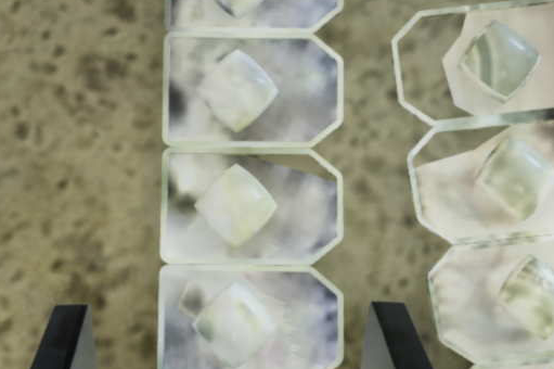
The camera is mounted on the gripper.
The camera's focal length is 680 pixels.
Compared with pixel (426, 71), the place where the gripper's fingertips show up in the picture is lower.
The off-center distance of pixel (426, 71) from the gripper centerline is 5cm right.
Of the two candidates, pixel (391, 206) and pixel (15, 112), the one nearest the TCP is pixel (391, 206).
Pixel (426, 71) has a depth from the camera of 17cm.
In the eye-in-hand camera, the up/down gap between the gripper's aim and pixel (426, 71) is 4cm up.
